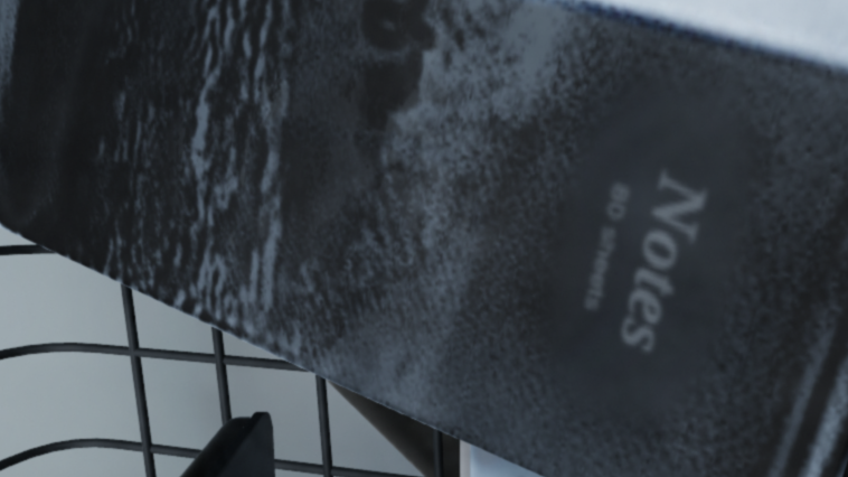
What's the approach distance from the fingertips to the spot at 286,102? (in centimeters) 2.2 centimeters from the fingertips.
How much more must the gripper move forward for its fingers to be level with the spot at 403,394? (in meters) Close to 0.011 meters.
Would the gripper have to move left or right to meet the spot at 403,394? Pretty sure it's left.
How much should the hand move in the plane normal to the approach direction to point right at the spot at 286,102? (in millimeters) You'd move 48 millimeters left and 56 millimeters up.
